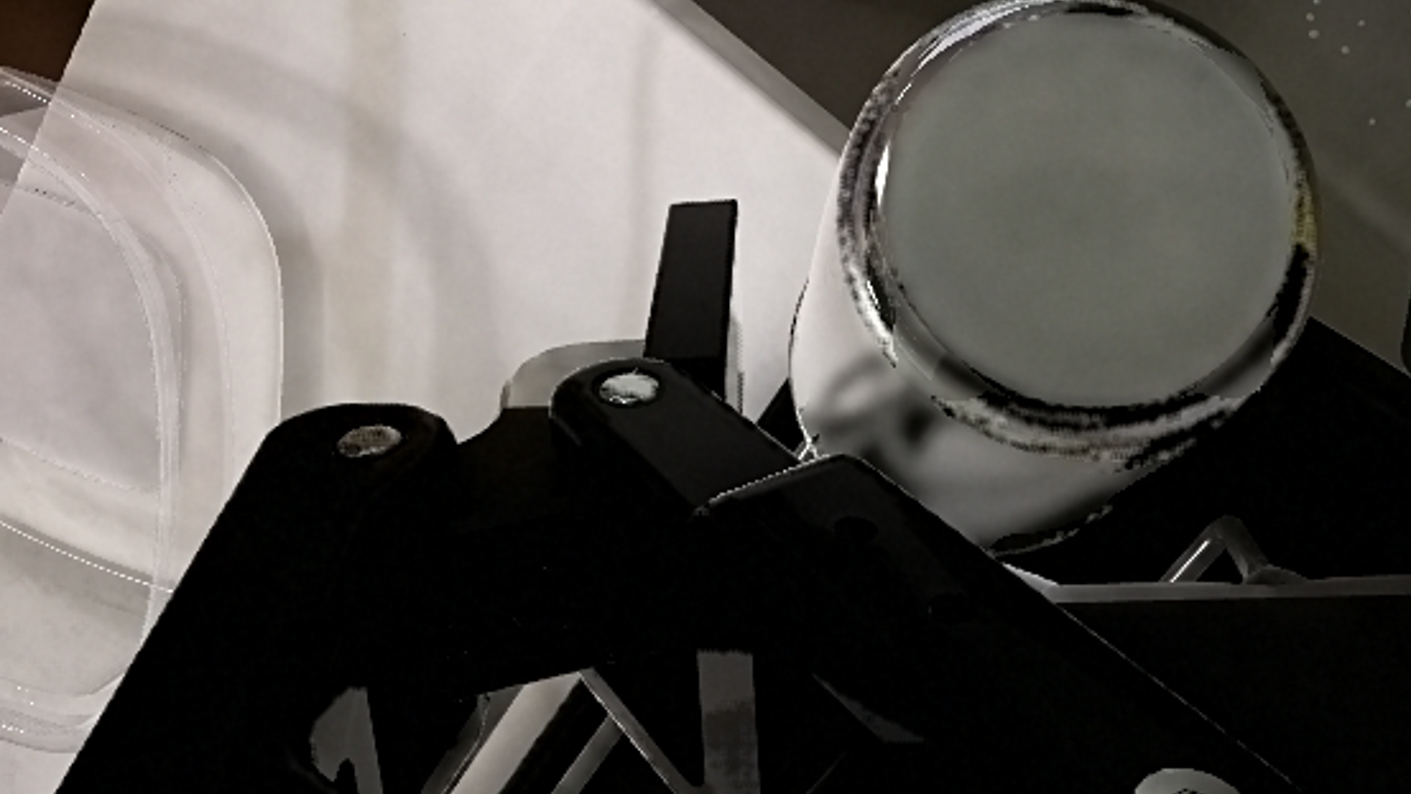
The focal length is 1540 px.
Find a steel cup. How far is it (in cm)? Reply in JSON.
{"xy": [1131, 307], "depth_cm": 16.8}
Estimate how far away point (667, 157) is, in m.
0.32
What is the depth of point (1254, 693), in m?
0.09
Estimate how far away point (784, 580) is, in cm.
8.9
